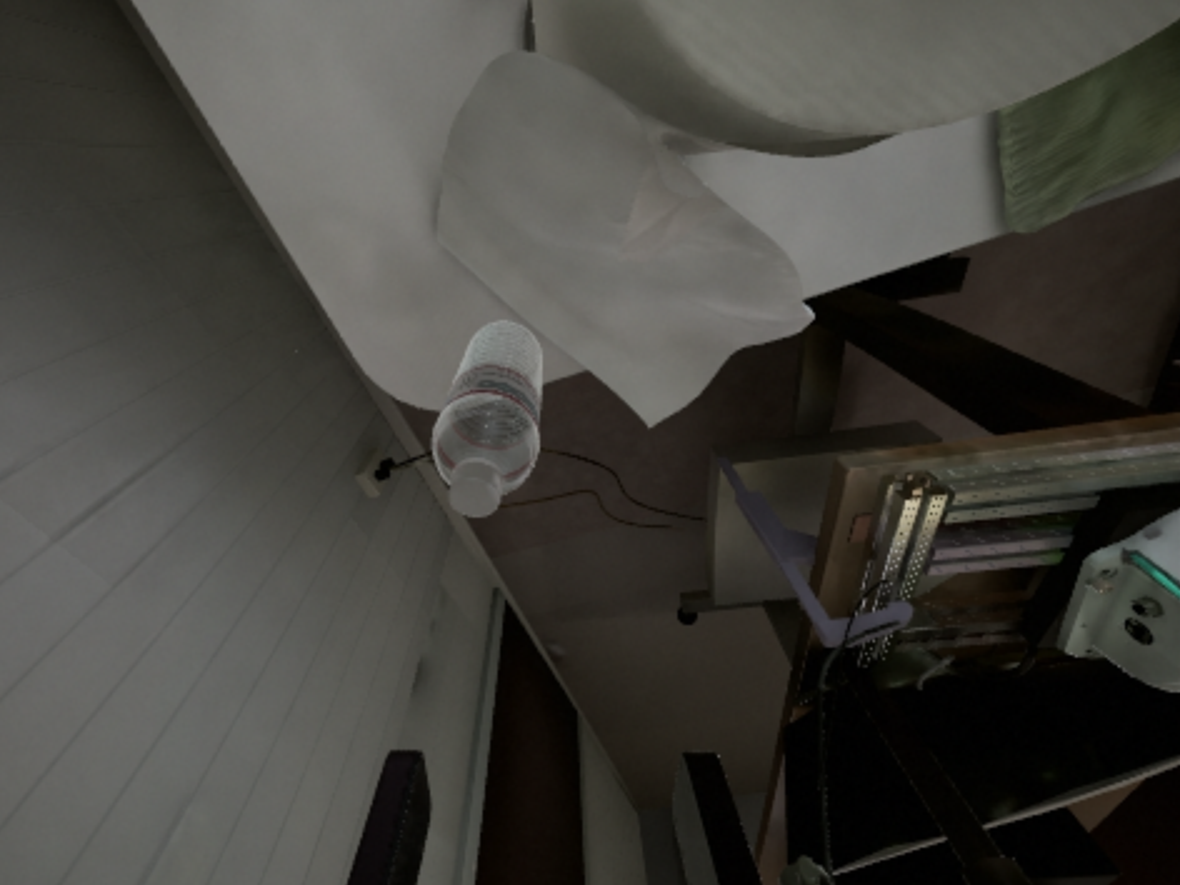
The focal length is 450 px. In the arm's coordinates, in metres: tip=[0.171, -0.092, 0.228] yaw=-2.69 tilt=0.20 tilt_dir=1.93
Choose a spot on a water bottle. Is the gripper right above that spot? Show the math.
Water bottle: at (486, 388)
Where the gripper would land: (552, 318)
Error right in the image ≈ -0.039 m
Error up in the image ≈ -0.001 m
Image right, in the arm's axes = (cos(yaw), sin(yaw)) = (cos(-2.69), sin(-2.69)) = (-0.900, -0.436)
Image up, in the arm's axes = (-sin(yaw), cos(yaw)) = (0.436, -0.900)
Move = error right × image right + error up × image up = -0.039 × (-0.900, -0.436) + (-0.001) × (0.436, -0.900) = (0.035, 0.018) m
New position = tip + move = (0.171, -0.092) + (0.035, 0.018) = (0.206, -0.074) m
Distance to move = √(0.035² + 0.018²) = 0.039 m
Lined up (within 0.02 m)? 0.039 ≥ 0.02, so no
